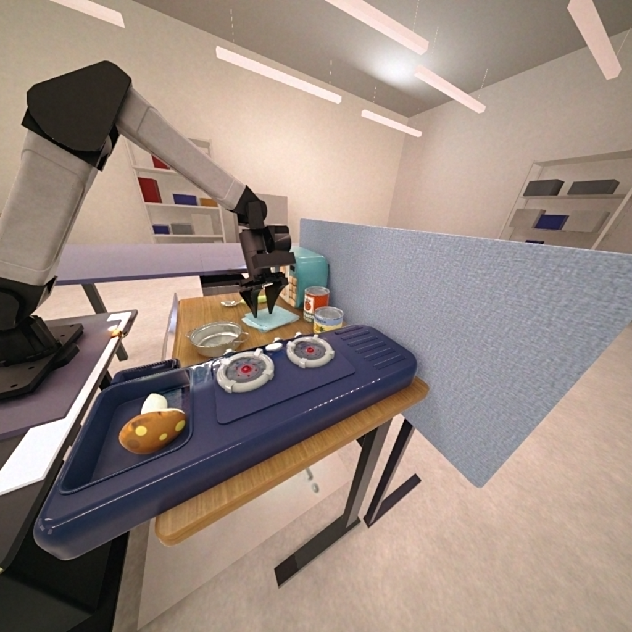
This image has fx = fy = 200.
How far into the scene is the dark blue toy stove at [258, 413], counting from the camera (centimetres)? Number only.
24.3

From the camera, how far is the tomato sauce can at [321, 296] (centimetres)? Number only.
50.3

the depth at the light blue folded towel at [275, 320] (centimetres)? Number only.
53.0

